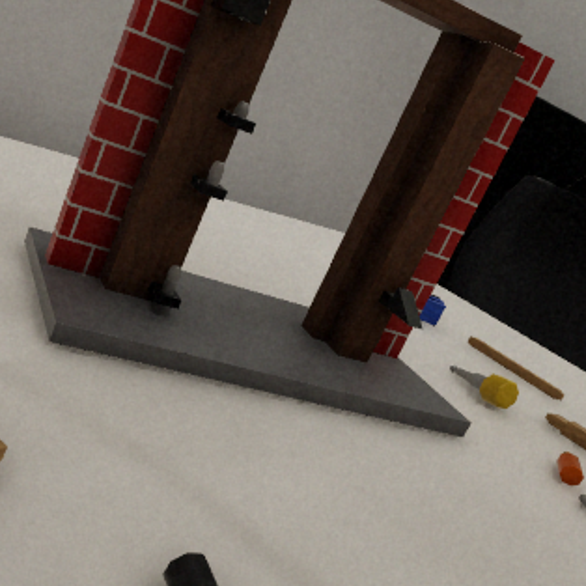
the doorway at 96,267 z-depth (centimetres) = 34.0
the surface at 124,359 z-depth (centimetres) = 29.7
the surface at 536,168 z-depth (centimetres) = 120.9
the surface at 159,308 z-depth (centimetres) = 34.0
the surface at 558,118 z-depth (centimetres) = 118.3
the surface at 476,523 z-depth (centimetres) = 30.5
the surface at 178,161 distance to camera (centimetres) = 32.2
